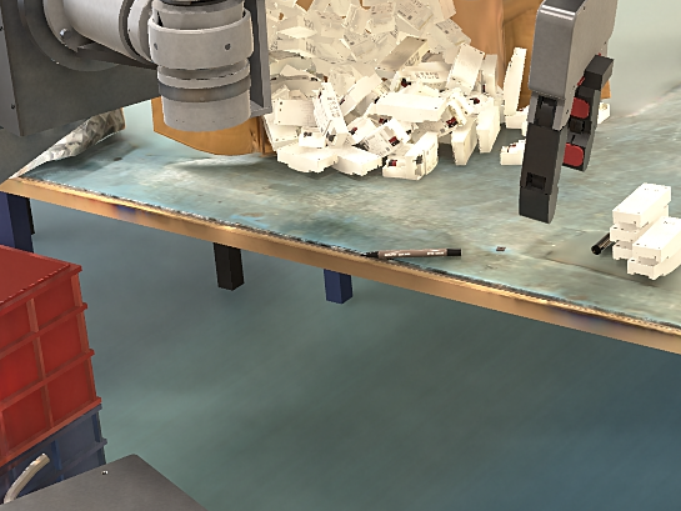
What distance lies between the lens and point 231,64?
1866 mm

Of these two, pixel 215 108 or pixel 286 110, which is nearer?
pixel 215 108

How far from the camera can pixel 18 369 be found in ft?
10.277

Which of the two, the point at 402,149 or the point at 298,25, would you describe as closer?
the point at 402,149

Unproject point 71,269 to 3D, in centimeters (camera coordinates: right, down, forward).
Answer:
(-42.8, 2.2, 317.9)

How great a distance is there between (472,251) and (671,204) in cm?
28.2

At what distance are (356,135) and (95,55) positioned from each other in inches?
31.70

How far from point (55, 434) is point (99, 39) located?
4.408 feet

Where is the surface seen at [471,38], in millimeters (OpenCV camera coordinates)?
(207, -343, 3159)

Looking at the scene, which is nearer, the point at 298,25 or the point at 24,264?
the point at 298,25

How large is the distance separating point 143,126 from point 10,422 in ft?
1.710

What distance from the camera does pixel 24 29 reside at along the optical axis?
2.063m

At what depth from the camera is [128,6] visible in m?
1.933

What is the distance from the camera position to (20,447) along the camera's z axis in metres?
3.155

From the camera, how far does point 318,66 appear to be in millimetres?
3122

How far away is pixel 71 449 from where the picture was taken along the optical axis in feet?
10.744

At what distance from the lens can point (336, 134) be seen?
2782mm
